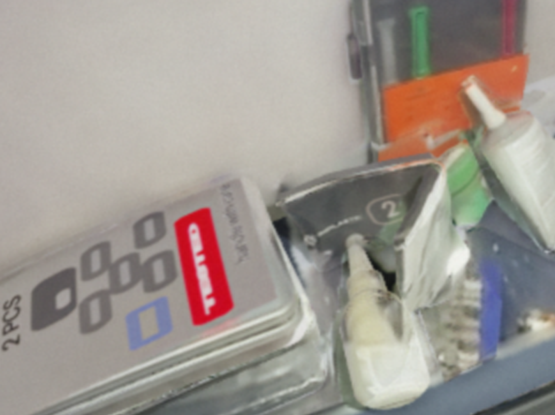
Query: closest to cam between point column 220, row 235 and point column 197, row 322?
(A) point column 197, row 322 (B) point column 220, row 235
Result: (A) point column 197, row 322
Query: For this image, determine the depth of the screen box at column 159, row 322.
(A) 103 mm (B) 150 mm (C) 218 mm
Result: (C) 218 mm
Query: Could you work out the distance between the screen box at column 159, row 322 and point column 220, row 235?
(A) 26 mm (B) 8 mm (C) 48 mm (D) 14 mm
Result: (C) 48 mm
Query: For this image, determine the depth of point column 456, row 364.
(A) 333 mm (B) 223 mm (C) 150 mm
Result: (B) 223 mm
